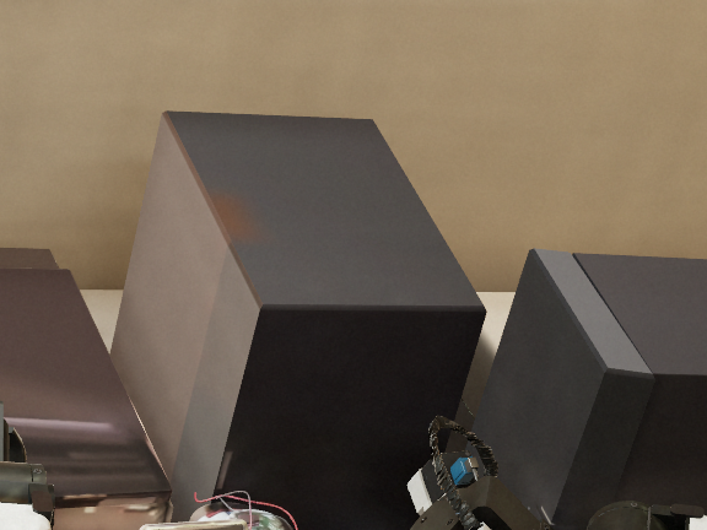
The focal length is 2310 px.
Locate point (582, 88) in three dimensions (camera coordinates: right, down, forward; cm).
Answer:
(24.1, -18.5, 243.1)

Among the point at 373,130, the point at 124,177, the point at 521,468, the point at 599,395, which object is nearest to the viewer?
the point at 599,395

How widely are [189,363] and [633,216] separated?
0.745 meters

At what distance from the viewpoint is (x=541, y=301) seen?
1.813m

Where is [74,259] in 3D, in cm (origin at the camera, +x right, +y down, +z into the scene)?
(-28.0, -0.6, 231.7)

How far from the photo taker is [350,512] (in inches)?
77.61

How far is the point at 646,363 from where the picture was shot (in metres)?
1.725

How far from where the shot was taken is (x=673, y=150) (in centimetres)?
252.2

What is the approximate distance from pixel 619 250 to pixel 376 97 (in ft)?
1.279

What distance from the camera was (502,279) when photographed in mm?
2534

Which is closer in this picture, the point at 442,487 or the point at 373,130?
the point at 442,487

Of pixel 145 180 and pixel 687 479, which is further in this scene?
pixel 145 180

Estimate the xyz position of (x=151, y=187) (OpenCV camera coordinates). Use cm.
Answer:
(-18.4, -7.1, 209.9)

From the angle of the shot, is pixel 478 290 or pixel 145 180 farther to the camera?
pixel 478 290

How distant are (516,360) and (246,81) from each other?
0.550 metres

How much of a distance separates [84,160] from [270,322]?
0.493 metres

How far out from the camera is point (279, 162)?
204.0cm

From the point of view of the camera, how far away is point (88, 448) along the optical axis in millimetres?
1897

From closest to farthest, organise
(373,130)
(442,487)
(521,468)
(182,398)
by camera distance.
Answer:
(442,487)
(521,468)
(182,398)
(373,130)

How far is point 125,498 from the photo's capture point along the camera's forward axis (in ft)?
6.101

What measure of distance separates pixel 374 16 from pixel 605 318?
0.619m

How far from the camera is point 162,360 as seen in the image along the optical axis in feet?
6.716

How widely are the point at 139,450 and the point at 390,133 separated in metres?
0.586
